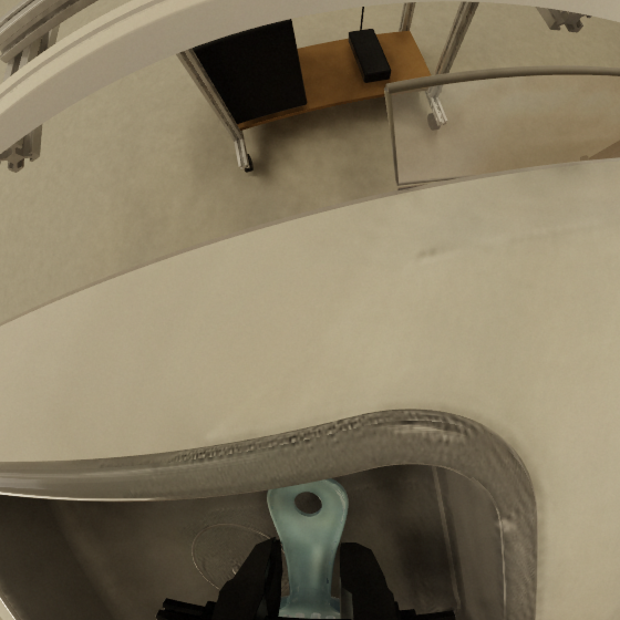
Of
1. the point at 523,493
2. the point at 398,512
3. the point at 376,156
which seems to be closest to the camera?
the point at 523,493

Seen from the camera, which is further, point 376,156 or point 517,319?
point 376,156

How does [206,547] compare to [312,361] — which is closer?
[312,361]

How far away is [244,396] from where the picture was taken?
81 mm

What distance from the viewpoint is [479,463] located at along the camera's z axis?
0.07 metres

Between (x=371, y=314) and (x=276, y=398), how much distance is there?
0.03 meters

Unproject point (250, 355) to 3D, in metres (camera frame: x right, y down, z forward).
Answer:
(-0.014, 0.010, 0.081)

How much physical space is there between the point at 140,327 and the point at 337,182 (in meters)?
0.74

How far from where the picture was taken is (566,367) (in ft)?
0.24

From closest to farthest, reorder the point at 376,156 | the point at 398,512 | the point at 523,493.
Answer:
the point at 523,493
the point at 398,512
the point at 376,156

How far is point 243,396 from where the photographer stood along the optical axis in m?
0.08

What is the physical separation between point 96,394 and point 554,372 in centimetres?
12.1

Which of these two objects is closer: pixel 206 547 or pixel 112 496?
pixel 112 496

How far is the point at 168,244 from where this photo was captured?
79.5cm

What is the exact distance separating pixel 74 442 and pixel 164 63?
1091 millimetres

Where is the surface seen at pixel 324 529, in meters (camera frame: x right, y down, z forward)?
(0.004, 0.087, 0.123)

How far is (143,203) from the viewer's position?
2.634ft

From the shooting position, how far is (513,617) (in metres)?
0.07

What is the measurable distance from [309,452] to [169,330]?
4.4 cm

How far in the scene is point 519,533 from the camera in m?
0.07

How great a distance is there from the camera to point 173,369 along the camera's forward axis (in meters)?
0.08

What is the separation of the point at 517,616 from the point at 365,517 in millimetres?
86

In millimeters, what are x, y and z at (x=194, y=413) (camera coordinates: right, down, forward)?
(-29, 25, 83)
